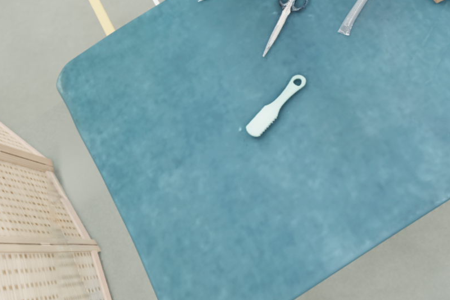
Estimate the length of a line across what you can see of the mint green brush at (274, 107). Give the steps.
True span: about 16.5 cm
Edge pixels: (250, 134), (303, 76)
Apparent span = sqrt((303 - 250)^2 + (134 - 76)^2) = 79 px
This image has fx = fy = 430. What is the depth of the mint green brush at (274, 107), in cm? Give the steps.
Depth = focal length * true span / apparent span = 430 * 16.5 / 79 = 89.8 cm
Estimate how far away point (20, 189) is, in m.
1.451
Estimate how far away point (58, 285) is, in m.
1.321
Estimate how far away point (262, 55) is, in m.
0.926
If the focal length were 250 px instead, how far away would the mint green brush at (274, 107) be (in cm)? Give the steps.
Depth = focal length * true span / apparent span = 250 * 16.5 / 79 = 52.2 cm
